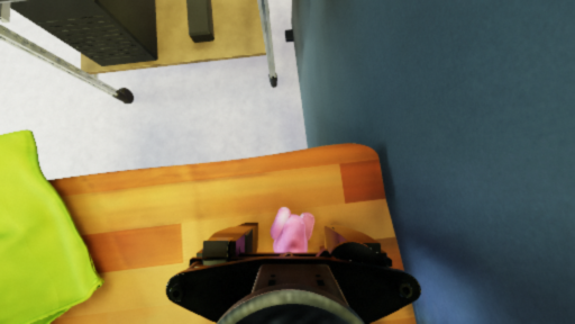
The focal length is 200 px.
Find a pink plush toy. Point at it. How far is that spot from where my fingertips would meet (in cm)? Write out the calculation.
Where the fingertips would meet: at (290, 242), depth ≈ 14.5 cm
Pink plush toy: at (291, 240), depth ≈ 13.5 cm
Forward = object depth - fingertip depth = 13.5 - 14.5 = -1.0 cm
Right of the fingertips ≈ 0.1 cm
Down from the fingertips ≈ -0.5 cm
Straight-line distance = sqrt(forward^2 + right^2 + down^2) = sqrt((-1.0)^2 + 0.1^2 + (-0.5)^2) = 1.1 cm
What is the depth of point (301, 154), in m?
0.16
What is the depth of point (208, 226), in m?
0.16
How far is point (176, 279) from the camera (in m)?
0.08
